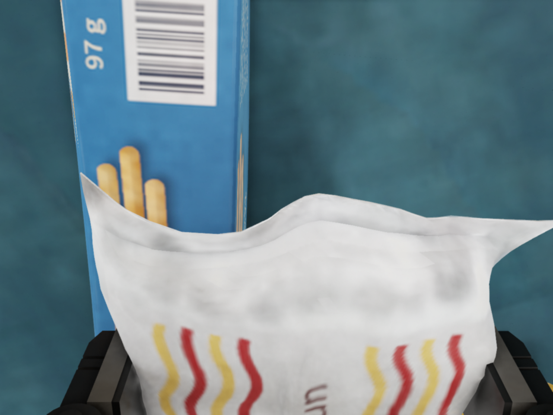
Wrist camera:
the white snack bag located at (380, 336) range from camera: 5.1 inches
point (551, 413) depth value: 4.9 inches
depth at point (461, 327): 5.2 inches
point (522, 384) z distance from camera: 5.3 inches
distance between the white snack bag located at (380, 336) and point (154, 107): 3.6 inches
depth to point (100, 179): 7.5 inches
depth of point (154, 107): 7.0 inches
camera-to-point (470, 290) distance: 5.1 inches
